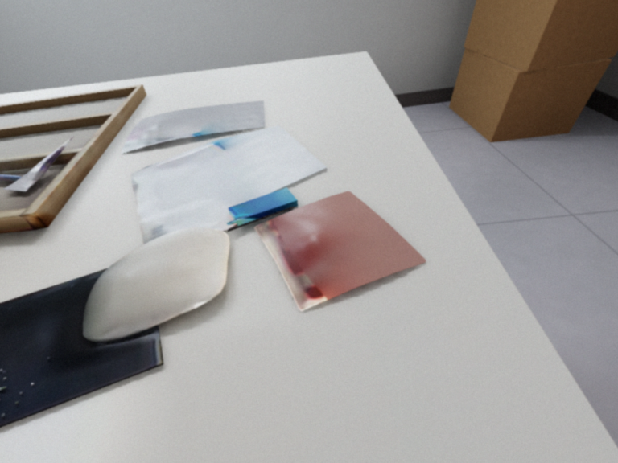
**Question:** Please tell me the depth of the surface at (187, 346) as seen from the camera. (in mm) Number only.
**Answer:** 192

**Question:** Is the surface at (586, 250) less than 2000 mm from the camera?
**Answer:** Yep

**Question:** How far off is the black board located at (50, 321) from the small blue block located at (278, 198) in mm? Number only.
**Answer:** 213

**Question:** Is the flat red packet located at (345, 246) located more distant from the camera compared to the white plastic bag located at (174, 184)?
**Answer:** Nope

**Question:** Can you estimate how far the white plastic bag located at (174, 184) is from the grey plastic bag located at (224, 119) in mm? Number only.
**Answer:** 170

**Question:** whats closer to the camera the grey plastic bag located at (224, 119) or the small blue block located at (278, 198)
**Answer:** small blue block

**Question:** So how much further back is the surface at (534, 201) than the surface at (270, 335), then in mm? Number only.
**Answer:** 1155

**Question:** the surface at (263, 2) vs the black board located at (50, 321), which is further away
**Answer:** surface at (263, 2)

